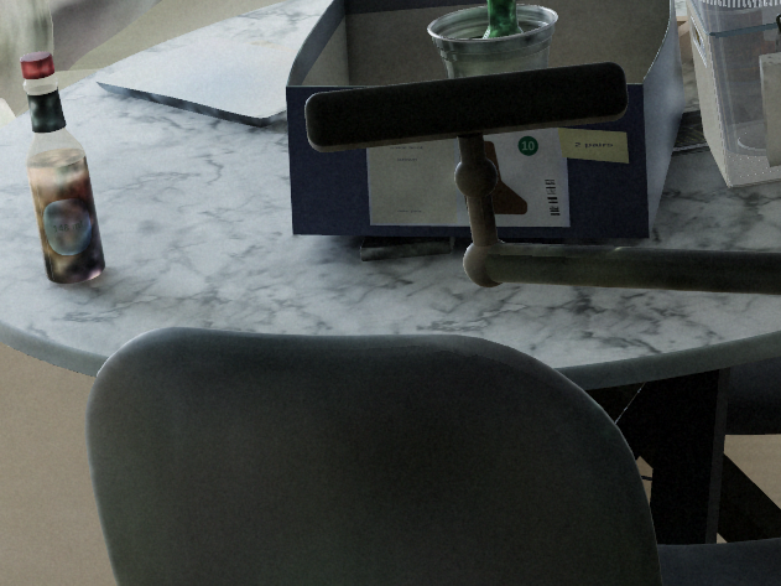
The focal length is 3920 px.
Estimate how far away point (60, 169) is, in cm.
291.1
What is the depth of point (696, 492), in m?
3.20
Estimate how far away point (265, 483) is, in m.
2.67
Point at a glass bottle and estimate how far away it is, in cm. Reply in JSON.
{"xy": [64, 202], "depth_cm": 291.9}
